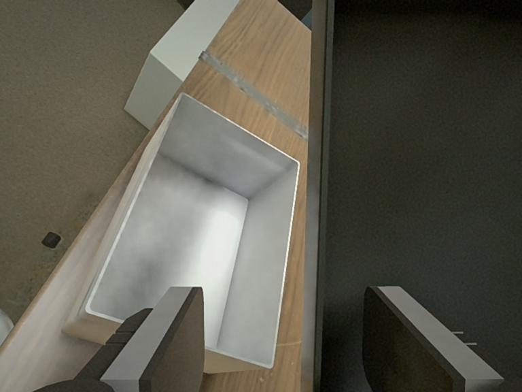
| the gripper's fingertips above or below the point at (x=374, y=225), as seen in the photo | below |
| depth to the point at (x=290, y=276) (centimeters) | 35 |
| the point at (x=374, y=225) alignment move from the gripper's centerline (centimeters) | right 2, up 2 |
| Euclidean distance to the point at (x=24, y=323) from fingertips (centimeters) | 21 |
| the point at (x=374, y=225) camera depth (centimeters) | 9 |
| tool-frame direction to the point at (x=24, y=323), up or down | down |
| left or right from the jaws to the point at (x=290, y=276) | right |
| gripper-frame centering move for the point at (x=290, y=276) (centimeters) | right 2, down 7 |
